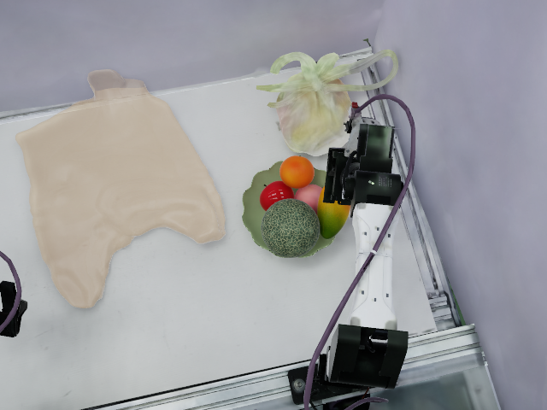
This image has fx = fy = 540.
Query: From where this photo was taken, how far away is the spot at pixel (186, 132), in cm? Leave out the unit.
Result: 131.2
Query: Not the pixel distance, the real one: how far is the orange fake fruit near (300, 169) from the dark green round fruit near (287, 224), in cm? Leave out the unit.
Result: 13.4
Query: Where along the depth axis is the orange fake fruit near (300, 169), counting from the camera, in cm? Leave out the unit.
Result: 115.0
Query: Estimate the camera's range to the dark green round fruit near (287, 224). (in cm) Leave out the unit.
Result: 108.6
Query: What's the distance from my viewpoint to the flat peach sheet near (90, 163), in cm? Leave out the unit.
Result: 123.4
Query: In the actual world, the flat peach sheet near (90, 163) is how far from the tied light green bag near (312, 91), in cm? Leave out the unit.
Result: 53.0
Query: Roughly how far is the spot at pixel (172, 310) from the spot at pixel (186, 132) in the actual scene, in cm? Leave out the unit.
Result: 42.6
